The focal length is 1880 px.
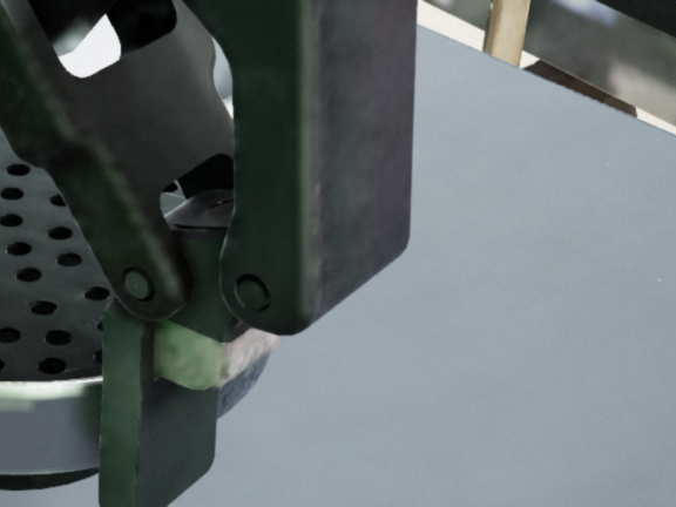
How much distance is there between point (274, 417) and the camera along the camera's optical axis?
1.332ft

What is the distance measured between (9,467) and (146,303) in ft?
0.15

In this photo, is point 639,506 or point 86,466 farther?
point 639,506

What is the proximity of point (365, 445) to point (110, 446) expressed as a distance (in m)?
0.14

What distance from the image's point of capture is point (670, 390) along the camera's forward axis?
0.43 metres

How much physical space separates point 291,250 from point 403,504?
162 millimetres

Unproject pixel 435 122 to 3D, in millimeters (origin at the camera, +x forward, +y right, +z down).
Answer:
(532, 28, -37)

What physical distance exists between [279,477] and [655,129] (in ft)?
0.66

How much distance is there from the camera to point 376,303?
44.9cm

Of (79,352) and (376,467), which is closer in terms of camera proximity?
(79,352)

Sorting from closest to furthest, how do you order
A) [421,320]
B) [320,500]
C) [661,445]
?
[320,500] < [661,445] < [421,320]

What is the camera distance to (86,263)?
0.31 metres

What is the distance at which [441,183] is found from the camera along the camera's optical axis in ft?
1.65

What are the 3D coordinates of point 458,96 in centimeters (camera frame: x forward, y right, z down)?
(54.7, 3.5, -4.6)

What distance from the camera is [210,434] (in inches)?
11.23

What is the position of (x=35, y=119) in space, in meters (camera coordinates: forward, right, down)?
(0.241, -0.039, -0.017)

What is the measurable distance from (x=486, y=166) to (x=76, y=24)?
270mm

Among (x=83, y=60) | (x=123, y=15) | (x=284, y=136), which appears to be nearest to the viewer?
(x=284, y=136)

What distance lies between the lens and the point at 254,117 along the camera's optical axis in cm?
22.7

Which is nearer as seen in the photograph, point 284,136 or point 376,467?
point 284,136

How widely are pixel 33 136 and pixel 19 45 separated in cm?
1.2

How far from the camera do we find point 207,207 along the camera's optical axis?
0.836ft

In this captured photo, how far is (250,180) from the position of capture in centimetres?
23.1
